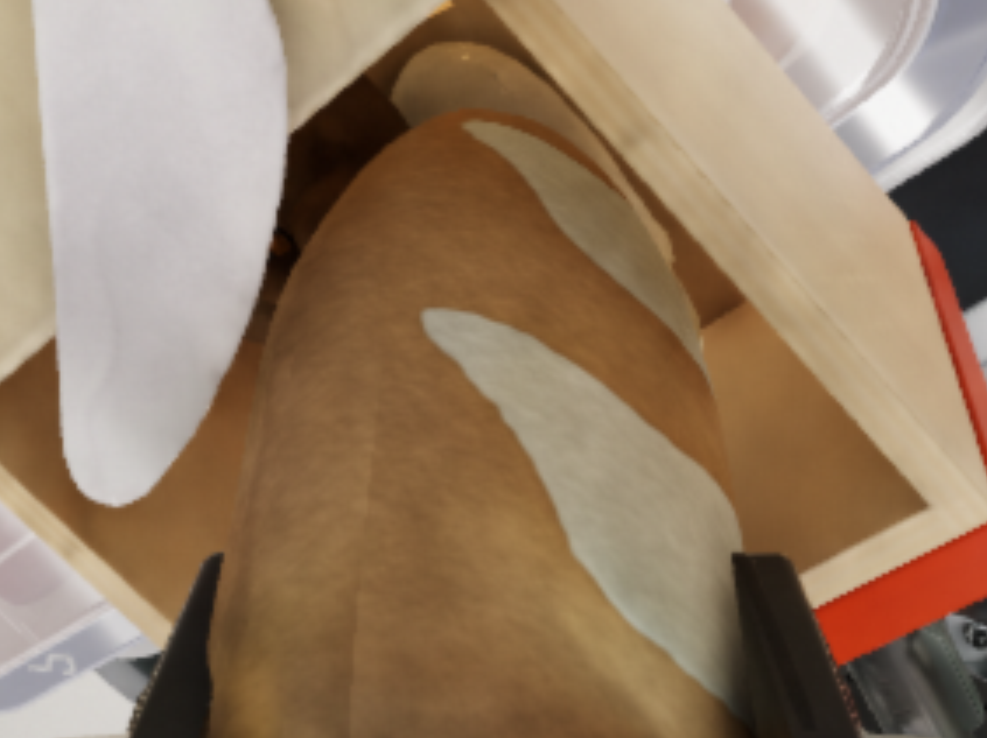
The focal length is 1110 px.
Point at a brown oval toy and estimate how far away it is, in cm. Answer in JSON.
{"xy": [484, 498], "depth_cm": 10.3}
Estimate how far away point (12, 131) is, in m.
0.125
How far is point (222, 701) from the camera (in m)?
0.097
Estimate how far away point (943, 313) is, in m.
0.175
